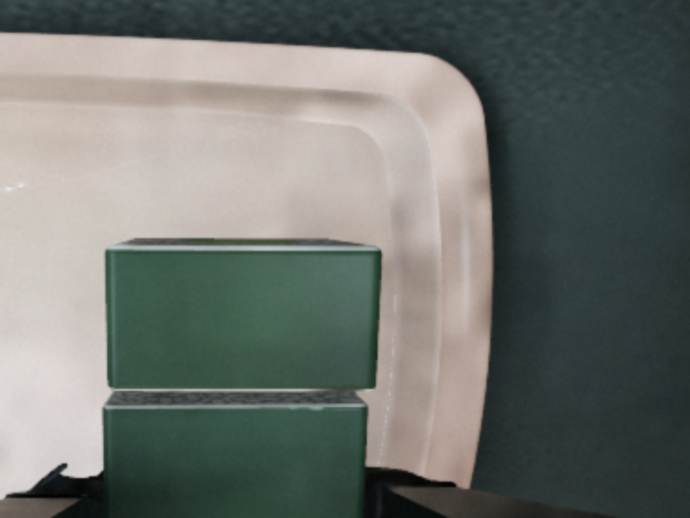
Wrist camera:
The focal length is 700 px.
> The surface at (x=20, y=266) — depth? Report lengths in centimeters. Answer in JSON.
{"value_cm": 16.7}
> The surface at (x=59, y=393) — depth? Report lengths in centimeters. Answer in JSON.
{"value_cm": 17.0}
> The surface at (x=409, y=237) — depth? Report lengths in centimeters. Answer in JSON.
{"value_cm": 17.9}
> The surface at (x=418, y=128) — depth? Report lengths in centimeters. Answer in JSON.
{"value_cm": 17.3}
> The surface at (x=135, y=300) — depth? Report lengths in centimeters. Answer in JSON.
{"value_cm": 9.0}
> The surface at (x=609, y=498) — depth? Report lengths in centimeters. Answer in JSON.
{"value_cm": 20.0}
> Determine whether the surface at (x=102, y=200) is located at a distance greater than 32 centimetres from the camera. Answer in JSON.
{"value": false}
